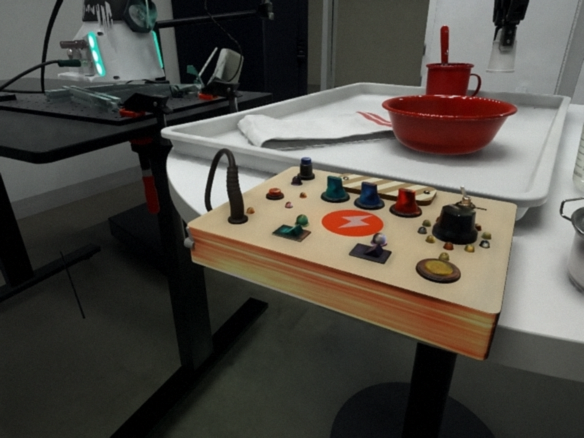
Tell me if the steel pot located at <576, 252> is nearer to the camera than 50 cm. Return JSON.
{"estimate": true}

Could you estimate how far the red mug located at <458, 85> is from the camera, in cm? Return JSON.
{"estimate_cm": 77.8}

In the actual world, the red bowl located at <422, 121> is how far from the steel pot located at <576, 252>, in cm? Return JSON.
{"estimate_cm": 25.7}

